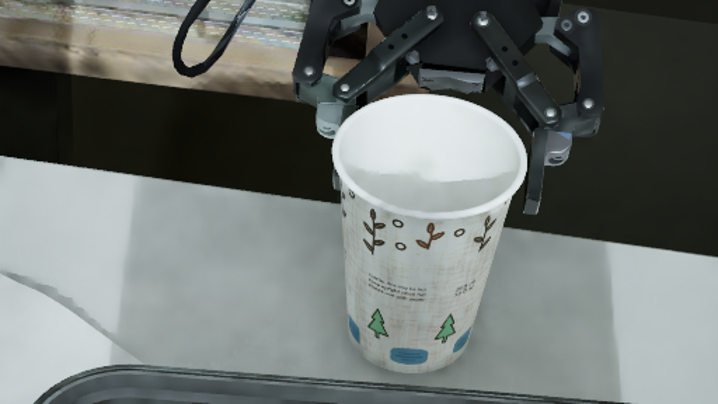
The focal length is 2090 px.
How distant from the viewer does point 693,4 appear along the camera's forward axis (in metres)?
2.81

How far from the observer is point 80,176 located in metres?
1.10

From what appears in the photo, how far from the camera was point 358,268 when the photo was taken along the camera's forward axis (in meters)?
0.97

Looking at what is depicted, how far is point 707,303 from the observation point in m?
1.05

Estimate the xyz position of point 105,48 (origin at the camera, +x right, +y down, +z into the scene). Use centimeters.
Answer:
(-16.7, -10.1, 137.7)

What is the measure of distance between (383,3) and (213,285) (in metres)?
0.16

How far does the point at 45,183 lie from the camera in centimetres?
109.1

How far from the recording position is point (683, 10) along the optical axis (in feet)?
9.18

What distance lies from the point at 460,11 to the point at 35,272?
247 mm

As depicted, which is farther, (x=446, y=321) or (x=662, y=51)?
(x=662, y=51)

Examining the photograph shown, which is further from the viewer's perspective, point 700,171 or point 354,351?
point 700,171

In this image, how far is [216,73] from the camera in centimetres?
137.9

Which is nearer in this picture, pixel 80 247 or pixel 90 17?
pixel 80 247

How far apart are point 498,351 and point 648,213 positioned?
1.48 m

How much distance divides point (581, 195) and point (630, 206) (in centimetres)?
5.9

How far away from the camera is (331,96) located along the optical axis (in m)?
1.01

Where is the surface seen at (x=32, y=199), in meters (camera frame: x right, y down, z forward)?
(-0.168, -0.001, 1.080)
